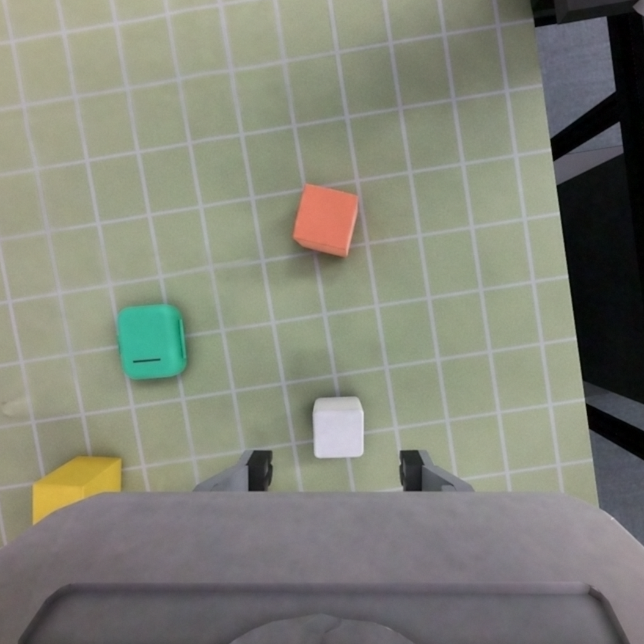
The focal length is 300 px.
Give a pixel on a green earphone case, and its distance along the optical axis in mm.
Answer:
(152, 345), 220 mm

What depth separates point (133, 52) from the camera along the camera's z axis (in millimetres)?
216

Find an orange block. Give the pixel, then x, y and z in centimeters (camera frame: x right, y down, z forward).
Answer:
(332,227), at (0.8, -6.1, 18.5)

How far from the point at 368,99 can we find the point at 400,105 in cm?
2.4

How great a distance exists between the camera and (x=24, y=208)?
237mm

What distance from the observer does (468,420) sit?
8.91 inches

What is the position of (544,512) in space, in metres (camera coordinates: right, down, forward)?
(0.079, 0.067, 0.106)

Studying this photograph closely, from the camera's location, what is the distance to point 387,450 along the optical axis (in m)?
0.235

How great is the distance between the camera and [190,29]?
0.210m

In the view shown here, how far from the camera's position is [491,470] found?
0.229 m

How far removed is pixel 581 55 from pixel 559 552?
1379mm

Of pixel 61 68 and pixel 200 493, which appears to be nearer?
pixel 200 493

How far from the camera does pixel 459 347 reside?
22.0cm

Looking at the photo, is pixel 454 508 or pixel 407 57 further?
pixel 407 57

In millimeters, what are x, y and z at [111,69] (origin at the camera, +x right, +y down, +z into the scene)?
(-153, -187, 219)

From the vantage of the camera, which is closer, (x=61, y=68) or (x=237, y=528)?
(x=237, y=528)

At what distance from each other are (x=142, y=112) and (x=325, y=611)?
0.298m

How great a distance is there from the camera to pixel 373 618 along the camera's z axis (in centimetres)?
8.1

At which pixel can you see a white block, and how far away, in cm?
[343,424], 20.3 cm

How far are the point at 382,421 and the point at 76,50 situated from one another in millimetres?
356
